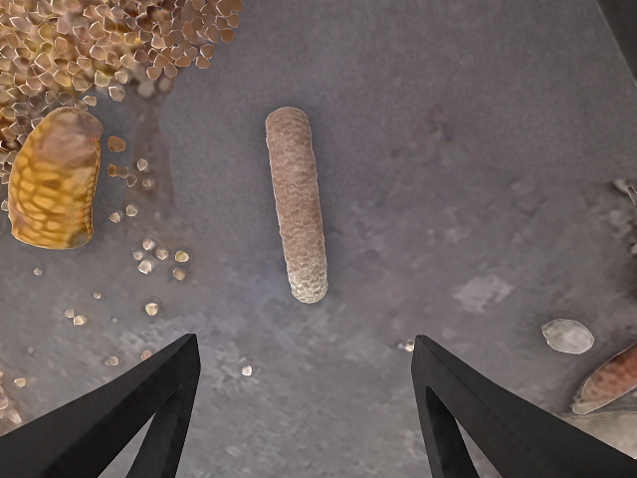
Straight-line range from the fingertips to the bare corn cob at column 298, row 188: 10.8 cm.
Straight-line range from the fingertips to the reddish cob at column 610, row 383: 24.7 cm.
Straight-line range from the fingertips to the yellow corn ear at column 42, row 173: 17.1 cm.
